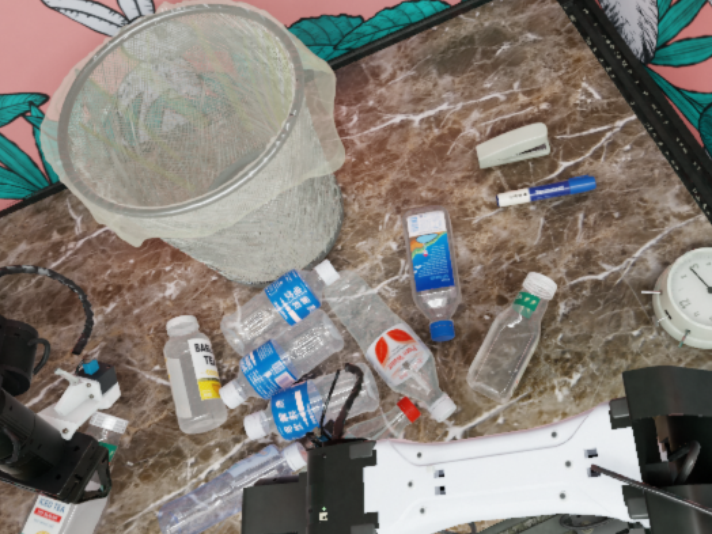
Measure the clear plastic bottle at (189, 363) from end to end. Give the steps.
Real size ≈ 14.4 cm
Edges: (180, 323), (206, 431)
Size in the image = √((206 − 180)² + (431 − 323)²) = 111 px
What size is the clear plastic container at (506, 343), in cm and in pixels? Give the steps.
Real size ≈ 15.1 cm
Edges: (484, 395), (538, 285)
Size in the image = √((538 − 484)² + (395 − 285)²) = 123 px
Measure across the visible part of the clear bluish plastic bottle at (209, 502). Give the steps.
Real size ≈ 16.0 cm
Edges: (161, 531), (285, 459)
Size in the image = √((285 − 161)² + (531 − 459)²) = 143 px
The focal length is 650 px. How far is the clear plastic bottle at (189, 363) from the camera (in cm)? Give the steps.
Distance from the camera = focal length × real size / size in the image = 650 × 14.4 / 111 = 84.3 cm
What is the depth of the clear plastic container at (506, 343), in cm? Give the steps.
Distance from the camera = focal length × real size / size in the image = 650 × 15.1 / 123 = 79.8 cm
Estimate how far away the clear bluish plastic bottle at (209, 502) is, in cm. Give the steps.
Distance from the camera = focal length × real size / size in the image = 650 × 16.0 / 143 = 72.7 cm
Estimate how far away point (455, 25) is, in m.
1.03
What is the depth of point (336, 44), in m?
1.05
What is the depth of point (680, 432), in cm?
39.3
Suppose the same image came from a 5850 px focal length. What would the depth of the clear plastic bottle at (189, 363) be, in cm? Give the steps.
Distance from the camera = focal length × real size / size in the image = 5850 × 14.4 / 111 = 758.9 cm
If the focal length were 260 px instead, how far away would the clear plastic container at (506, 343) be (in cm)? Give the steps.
Distance from the camera = focal length × real size / size in the image = 260 × 15.1 / 123 = 31.9 cm
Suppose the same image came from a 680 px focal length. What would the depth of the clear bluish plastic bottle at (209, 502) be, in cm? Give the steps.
Distance from the camera = focal length × real size / size in the image = 680 × 16.0 / 143 = 76.1 cm
